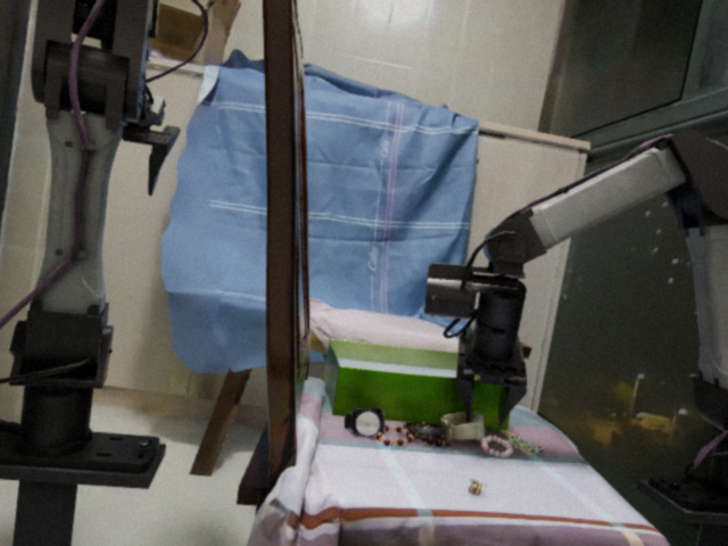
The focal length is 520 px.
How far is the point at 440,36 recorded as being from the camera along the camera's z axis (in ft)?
7.048

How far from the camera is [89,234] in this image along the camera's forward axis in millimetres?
503

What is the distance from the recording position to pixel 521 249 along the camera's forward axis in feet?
2.121

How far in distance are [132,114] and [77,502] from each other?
3.284 ft

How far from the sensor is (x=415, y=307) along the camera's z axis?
66.64 inches

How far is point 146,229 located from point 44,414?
1.250 m

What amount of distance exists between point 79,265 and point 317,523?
0.343 meters

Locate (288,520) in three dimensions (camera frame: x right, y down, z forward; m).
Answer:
(-0.071, 0.232, 0.488)

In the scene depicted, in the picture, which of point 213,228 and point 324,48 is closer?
point 213,228

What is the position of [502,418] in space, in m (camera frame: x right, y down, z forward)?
(0.194, 0.204, 0.741)

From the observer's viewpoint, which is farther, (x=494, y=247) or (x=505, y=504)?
(x=494, y=247)

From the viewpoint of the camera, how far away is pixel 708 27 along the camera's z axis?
1.325 metres

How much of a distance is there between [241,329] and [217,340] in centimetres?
7.6

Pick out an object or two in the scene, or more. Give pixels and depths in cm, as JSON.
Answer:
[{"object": "cream watch", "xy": [477, 432], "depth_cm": 73.7}, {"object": "wooden chair", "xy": [292, 350], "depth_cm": 50.4}, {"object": "black watch", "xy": [366, 422], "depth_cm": 70.2}]

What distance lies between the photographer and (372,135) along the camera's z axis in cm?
169.2

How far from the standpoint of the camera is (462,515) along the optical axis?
52.6 centimetres

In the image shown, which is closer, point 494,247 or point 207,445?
point 494,247

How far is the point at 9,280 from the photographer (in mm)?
1402
